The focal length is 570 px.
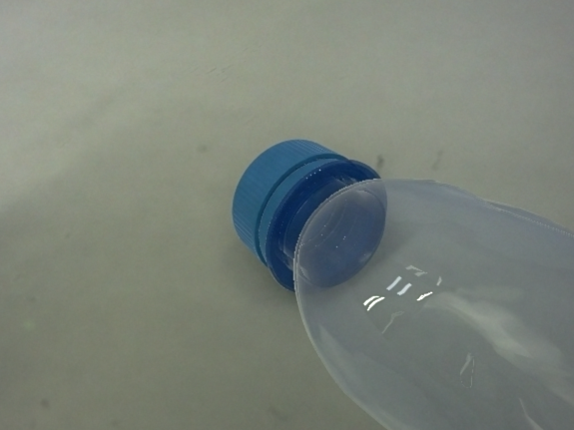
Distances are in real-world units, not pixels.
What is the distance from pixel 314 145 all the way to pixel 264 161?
0.044 feet

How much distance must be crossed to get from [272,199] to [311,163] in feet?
0.040

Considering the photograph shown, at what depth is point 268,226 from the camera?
124 mm

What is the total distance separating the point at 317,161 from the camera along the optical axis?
0.128 metres

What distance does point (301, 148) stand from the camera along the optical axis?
0.132m

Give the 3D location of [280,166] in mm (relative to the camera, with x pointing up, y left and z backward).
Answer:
(11, 2, -128)

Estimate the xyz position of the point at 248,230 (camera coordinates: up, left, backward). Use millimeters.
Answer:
(-4, 9, -131)

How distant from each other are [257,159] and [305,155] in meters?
0.012

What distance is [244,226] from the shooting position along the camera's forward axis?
0.434 ft

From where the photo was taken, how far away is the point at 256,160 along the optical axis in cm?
13.4

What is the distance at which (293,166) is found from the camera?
126mm

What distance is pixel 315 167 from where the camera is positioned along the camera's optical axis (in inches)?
4.94

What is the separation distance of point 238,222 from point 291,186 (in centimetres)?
1.9

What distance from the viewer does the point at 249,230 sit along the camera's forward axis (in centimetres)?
13.1

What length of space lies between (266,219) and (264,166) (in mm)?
14

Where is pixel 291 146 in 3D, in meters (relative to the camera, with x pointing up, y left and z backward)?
(0.016, -0.001, -0.134)

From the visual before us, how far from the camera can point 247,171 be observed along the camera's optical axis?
0.133 metres
